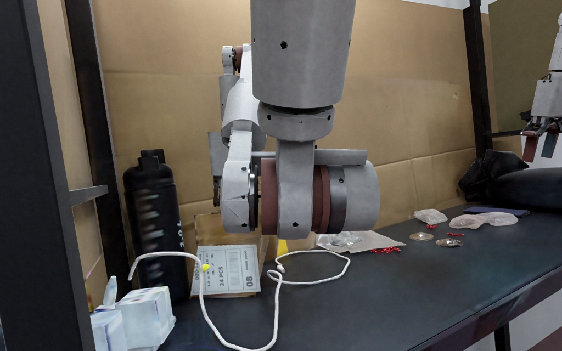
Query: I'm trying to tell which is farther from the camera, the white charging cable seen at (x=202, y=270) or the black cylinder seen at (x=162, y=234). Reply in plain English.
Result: The black cylinder is the more distant one.
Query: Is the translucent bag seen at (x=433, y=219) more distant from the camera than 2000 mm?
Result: no
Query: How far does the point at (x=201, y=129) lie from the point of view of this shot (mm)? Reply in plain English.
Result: Roughly 630 mm from the viewpoint.
